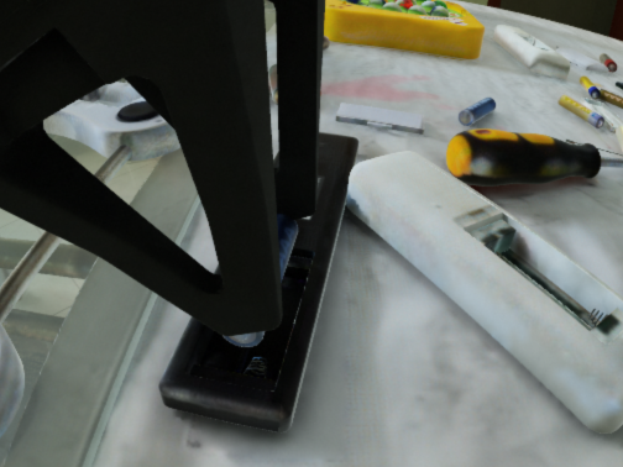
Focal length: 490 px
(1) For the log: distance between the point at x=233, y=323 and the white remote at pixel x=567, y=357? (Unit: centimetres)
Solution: 9.3 cm
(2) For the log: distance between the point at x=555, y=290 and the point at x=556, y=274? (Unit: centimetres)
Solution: 0.6 cm
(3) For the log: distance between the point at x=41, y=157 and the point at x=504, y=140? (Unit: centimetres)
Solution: 19.6 cm
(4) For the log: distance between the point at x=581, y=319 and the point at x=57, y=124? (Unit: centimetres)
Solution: 26.9 cm
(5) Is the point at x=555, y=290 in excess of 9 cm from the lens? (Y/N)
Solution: Y
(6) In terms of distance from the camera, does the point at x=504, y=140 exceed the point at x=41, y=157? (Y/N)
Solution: Y
